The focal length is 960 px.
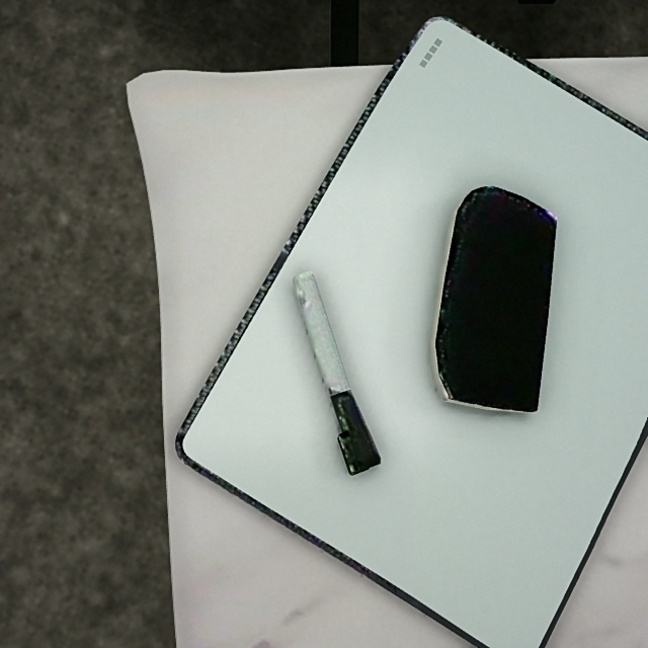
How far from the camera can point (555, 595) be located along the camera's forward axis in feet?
1.68

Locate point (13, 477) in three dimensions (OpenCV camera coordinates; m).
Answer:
(-0.387, 0.192, 1.193)

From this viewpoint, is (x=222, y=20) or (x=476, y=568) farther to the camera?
(x=222, y=20)

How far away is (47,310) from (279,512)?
2.600 feet

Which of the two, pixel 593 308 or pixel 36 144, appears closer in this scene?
pixel 593 308

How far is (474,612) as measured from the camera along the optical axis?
509 millimetres

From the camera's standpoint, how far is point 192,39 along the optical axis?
127.4 centimetres

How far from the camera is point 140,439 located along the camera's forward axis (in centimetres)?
120.8

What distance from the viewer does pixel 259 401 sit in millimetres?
516

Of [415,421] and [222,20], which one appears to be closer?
[415,421]

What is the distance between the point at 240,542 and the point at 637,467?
222 millimetres

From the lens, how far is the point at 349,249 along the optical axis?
0.53 metres

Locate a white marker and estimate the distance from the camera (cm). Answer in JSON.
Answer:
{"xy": [312, 317], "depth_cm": 51.0}

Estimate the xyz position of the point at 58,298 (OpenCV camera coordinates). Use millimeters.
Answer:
(-340, -33, 1223)

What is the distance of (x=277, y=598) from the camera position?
0.51 meters

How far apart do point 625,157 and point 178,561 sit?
335 mm

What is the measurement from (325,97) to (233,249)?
10.2 centimetres

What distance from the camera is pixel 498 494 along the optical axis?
0.52m
